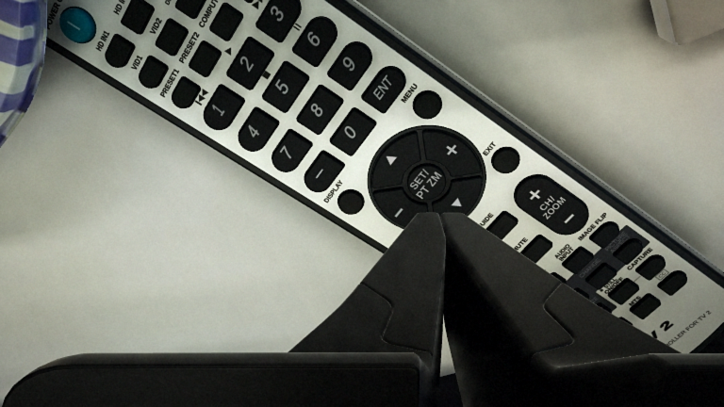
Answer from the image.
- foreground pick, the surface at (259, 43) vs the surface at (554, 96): The surface at (259, 43).
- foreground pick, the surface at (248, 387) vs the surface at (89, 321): The surface at (248, 387).
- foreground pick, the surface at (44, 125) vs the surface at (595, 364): The surface at (595, 364).
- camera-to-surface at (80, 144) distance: 0.175 m.
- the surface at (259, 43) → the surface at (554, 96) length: 0.082 m.
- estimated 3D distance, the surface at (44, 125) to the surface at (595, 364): 0.172 m.
